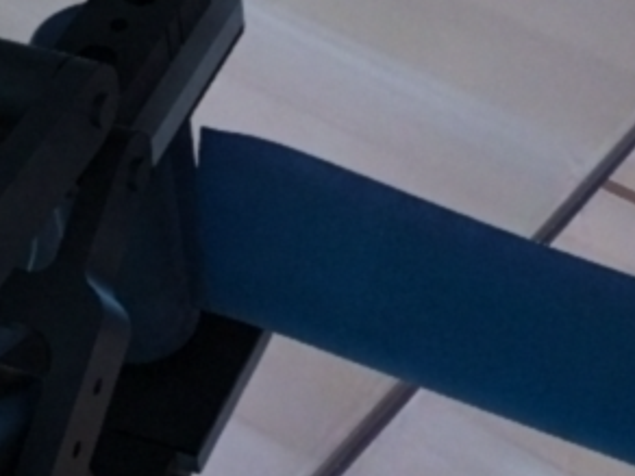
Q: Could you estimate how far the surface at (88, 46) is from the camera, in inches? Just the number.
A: 11.0
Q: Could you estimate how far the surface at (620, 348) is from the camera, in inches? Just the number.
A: 12.2
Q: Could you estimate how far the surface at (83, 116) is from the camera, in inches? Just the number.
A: 9.8
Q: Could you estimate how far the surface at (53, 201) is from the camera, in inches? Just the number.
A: 9.7
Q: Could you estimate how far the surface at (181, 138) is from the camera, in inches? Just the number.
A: 12.1
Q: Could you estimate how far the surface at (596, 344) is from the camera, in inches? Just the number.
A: 12.2
